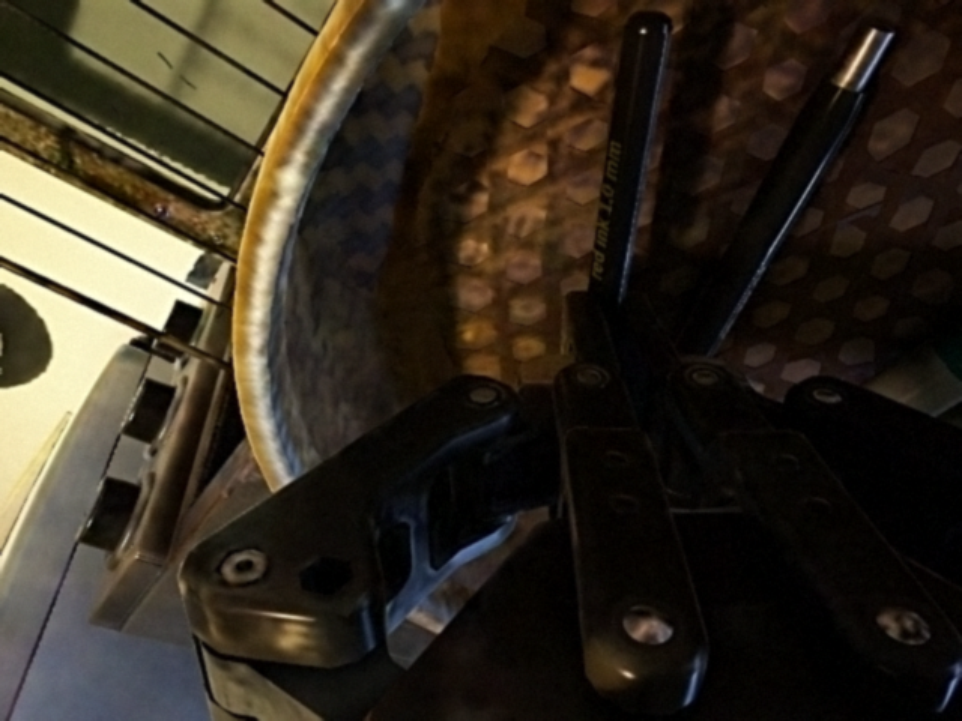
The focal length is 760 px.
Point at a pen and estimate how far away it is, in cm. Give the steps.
Position in the image: (797, 165)
Endpoints: (763, 177), (805, 201)
Apparent size = √((805 - 763)² + (201 - 177)²) = 48 px
True size ≈ 1.0 cm
Distance from the camera = focal length × true size / apparent size = 760 × 1.0 / 48 = 15.8 cm
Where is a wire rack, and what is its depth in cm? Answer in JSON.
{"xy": [142, 329], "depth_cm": 33.6}
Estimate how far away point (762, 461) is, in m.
0.098
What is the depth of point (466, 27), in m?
0.147
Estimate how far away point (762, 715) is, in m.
0.073
